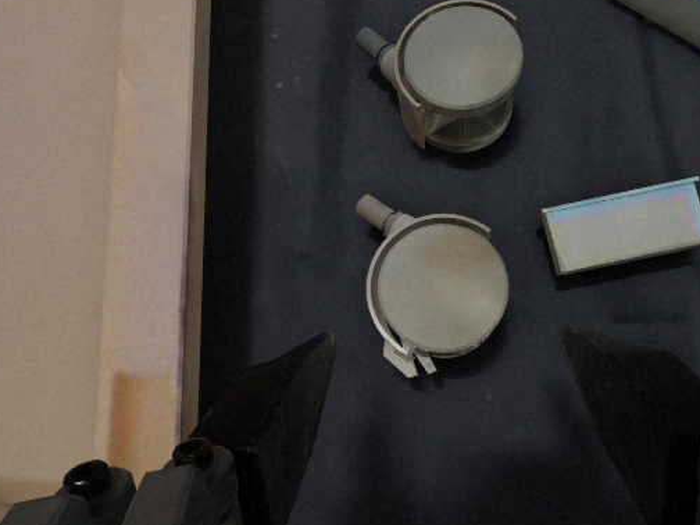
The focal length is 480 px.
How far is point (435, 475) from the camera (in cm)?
17.8
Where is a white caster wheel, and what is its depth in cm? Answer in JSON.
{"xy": [434, 293], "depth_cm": 15.4}
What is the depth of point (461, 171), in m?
0.202
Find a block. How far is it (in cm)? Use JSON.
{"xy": [679, 3], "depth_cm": 19.4}
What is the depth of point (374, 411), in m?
0.185
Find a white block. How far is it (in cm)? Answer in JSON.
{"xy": [657, 218], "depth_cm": 17.3}
